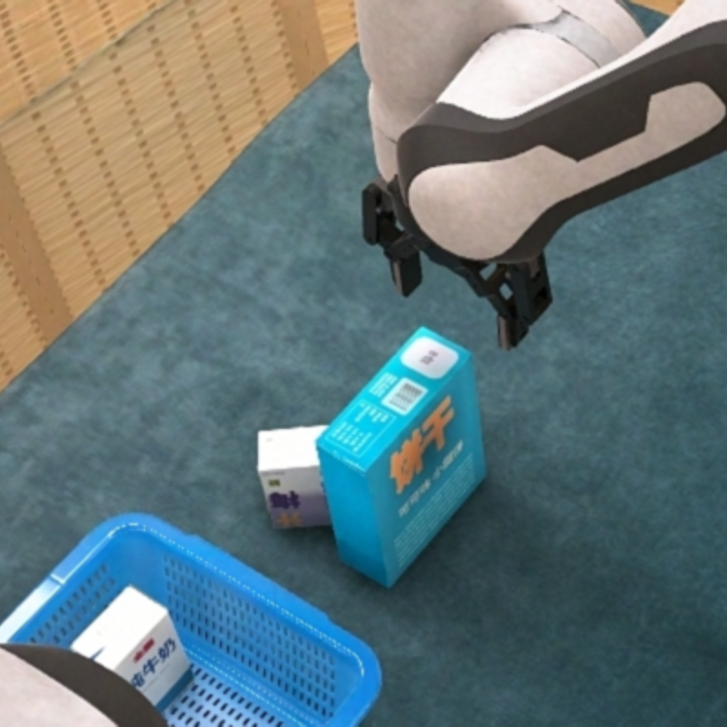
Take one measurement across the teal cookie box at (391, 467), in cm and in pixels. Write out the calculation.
True size ≈ 17.2 cm
Opposite edges: (334, 535), (474, 372)
Size in pixels = √((474 − 334)² + (535 − 372)²) = 215 px
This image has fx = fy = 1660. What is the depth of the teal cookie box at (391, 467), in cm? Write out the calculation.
Distance from the camera = focal length × true size / size in pixels = 1660 × 17.2 / 215 = 132.8 cm
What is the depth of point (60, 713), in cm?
64.1
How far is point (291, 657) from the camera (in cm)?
124.1
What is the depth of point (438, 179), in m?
0.888
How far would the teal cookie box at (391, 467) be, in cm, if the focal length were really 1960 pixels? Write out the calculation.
Distance from the camera = focal length × true size / size in pixels = 1960 × 17.2 / 215 = 156.8 cm
